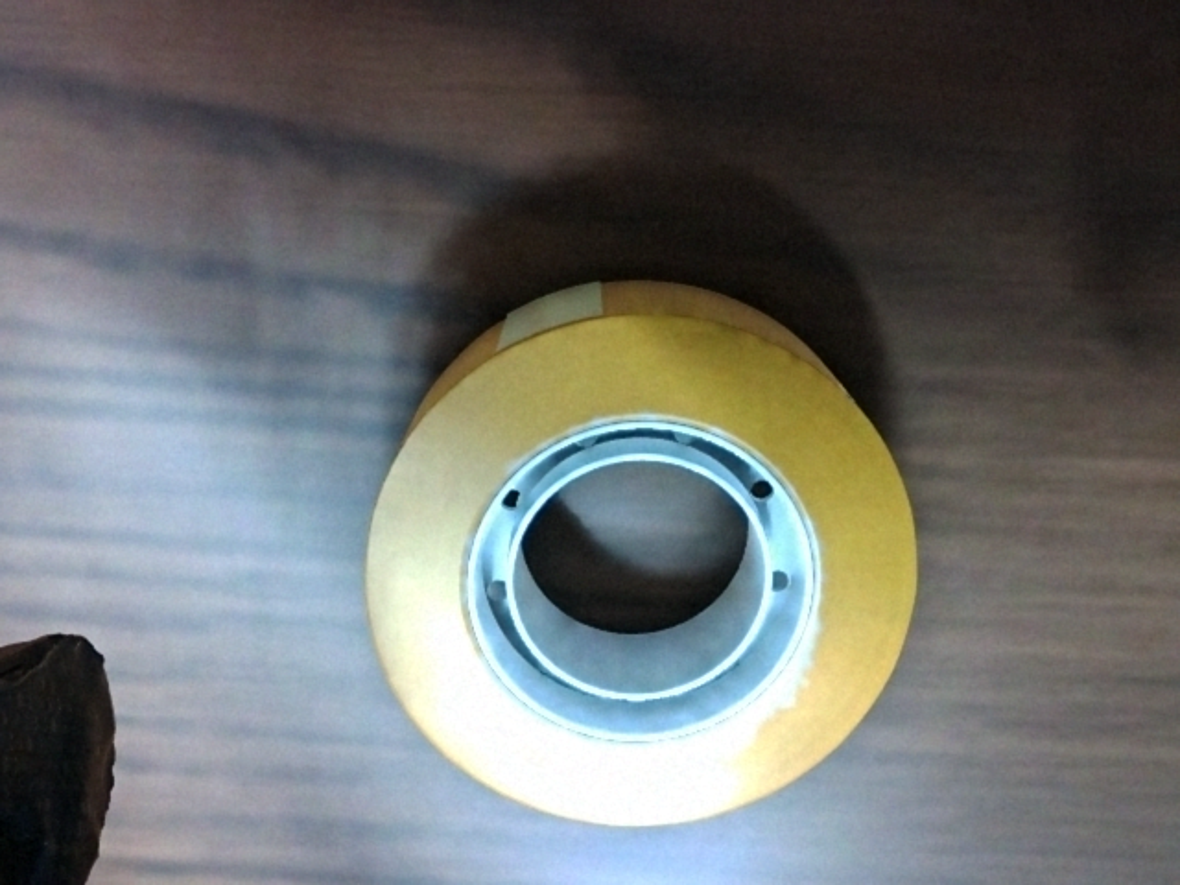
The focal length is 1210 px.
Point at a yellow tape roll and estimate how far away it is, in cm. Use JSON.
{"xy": [520, 415], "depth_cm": 11.4}
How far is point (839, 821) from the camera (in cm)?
15.1
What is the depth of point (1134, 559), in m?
0.14
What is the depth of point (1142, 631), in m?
0.14
